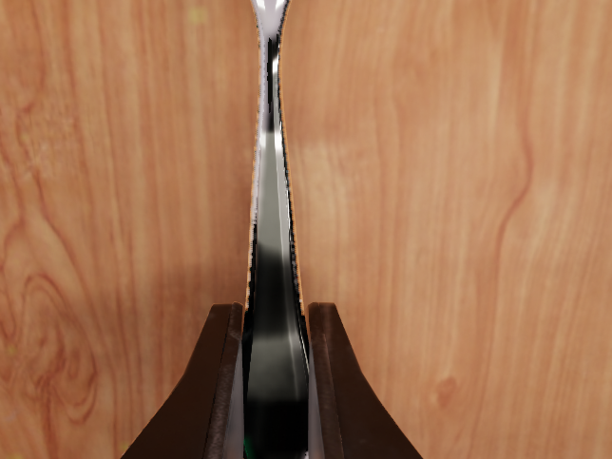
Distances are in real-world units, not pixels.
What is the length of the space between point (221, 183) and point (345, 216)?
0.029m

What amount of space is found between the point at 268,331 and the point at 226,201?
4.1 centimetres

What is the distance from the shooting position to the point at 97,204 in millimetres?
176

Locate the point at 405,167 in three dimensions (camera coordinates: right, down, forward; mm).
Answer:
(22, -14, 172)

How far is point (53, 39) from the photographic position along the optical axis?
0.522ft

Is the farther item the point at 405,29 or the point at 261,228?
the point at 405,29

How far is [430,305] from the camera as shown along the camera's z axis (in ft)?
0.614

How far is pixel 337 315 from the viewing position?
0.503 feet

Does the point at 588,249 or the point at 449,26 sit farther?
the point at 588,249

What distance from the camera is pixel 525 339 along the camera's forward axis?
0.191 metres

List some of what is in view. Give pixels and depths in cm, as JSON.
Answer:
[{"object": "silver fork", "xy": [273, 418], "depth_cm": 15.5}]

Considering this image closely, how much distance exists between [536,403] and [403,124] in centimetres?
8.5

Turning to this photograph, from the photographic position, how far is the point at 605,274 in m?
0.183

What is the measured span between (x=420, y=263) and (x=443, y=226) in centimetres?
1.1

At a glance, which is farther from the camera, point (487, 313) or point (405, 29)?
point (487, 313)

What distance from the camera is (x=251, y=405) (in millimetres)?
154

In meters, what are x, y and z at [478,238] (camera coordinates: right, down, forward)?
(0.040, 0.002, 0.179)

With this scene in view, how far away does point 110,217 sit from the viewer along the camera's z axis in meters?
0.177
